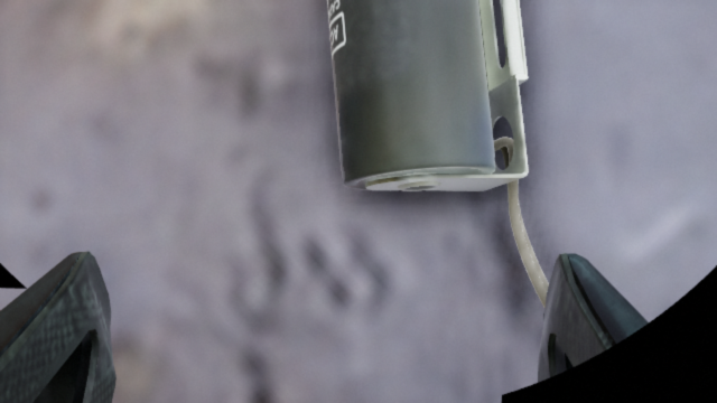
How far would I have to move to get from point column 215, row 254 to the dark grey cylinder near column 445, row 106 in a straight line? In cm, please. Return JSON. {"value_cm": 7.2}
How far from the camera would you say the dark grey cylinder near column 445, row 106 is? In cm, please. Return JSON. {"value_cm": 15.0}
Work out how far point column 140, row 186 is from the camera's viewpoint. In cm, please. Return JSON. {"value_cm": 18.7}
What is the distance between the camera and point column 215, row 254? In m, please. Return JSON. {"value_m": 0.184}
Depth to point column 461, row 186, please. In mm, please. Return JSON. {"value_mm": 169}
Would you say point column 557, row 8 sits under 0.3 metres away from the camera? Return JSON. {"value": true}
